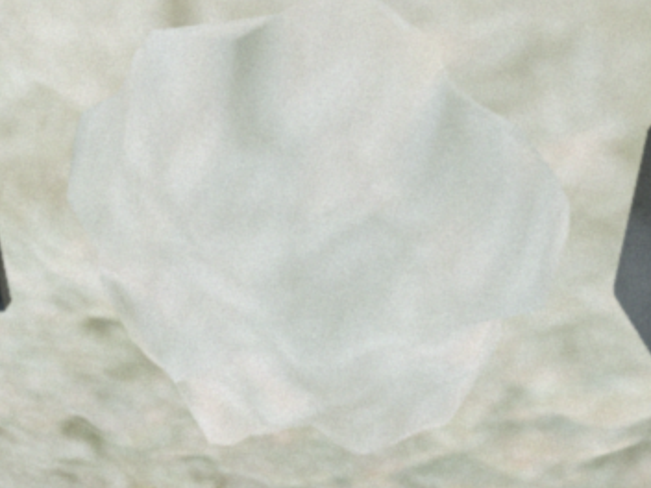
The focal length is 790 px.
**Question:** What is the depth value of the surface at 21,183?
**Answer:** 4.0 inches

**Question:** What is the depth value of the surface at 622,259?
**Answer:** 3.0 inches

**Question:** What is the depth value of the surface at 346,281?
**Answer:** 2.4 inches

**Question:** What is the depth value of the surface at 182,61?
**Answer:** 2.5 inches

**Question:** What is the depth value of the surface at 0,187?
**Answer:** 4.0 inches

